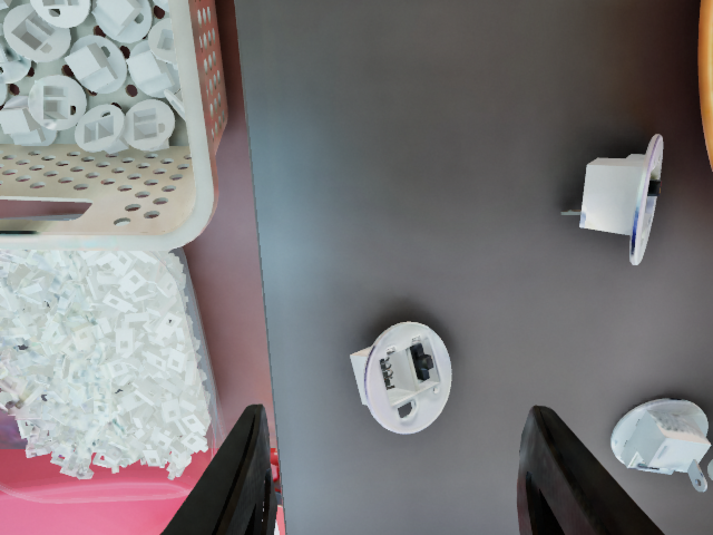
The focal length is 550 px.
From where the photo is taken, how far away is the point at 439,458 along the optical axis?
205 millimetres

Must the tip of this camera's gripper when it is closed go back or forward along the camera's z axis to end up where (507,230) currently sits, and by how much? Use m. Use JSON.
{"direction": "forward", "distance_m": 0.049}

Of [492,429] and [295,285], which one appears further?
[492,429]

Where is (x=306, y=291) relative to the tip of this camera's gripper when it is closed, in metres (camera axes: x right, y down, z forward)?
(-0.023, -0.026, 0.059)

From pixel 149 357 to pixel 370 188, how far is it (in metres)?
0.28

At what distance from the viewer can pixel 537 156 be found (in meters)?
0.15

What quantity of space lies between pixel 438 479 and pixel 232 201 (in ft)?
0.80

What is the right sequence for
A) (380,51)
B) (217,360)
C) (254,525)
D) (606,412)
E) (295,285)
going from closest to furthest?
(254,525) < (380,51) < (295,285) < (606,412) < (217,360)

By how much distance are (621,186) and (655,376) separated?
85 millimetres

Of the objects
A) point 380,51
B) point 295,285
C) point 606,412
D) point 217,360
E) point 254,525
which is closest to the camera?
point 254,525

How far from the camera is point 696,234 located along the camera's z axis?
16.3cm

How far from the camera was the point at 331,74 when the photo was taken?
0.465 ft

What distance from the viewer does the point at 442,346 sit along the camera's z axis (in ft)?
0.57

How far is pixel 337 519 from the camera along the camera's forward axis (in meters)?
0.22

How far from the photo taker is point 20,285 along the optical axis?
35.2cm

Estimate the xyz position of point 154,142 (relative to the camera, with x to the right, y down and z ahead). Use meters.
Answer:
(-0.122, -0.076, 0.334)

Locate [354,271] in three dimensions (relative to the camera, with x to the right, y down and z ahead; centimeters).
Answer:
(-0.1, 0.1, 16.8)

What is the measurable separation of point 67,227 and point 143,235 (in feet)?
0.13

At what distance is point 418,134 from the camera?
0.15 meters

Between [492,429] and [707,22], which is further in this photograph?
[492,429]

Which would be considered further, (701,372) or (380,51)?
(701,372)

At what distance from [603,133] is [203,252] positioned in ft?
1.01

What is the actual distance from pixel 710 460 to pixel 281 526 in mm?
686

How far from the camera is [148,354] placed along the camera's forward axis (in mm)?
382

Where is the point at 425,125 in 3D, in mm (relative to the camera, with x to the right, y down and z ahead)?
(18, -38, 148)

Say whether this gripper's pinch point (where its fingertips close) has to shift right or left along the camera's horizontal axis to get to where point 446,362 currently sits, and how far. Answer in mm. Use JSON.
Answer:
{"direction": "right", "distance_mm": 21}

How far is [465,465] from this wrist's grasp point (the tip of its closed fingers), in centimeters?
10.7
